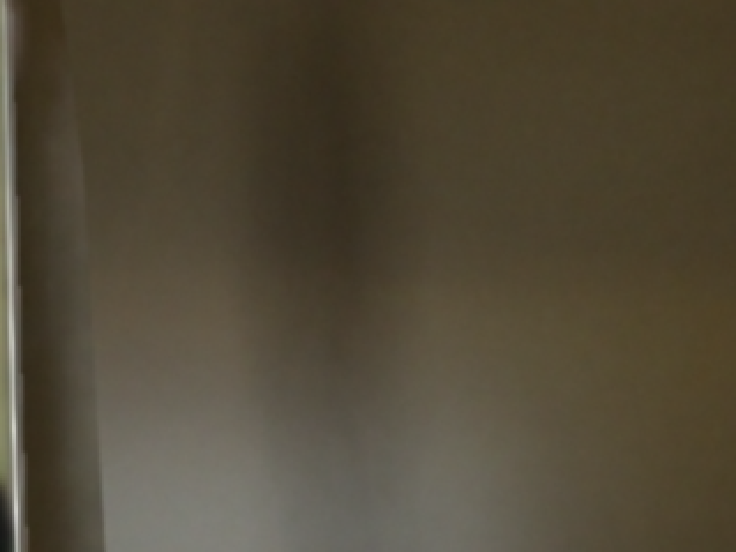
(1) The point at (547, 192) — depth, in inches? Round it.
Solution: 8 inches
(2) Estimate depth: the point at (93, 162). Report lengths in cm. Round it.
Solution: 20 centimeters
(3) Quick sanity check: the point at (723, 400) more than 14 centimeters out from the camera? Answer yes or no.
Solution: Yes
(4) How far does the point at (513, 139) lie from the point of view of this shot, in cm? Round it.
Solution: 20 centimeters
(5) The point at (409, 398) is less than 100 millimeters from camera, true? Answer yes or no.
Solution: No
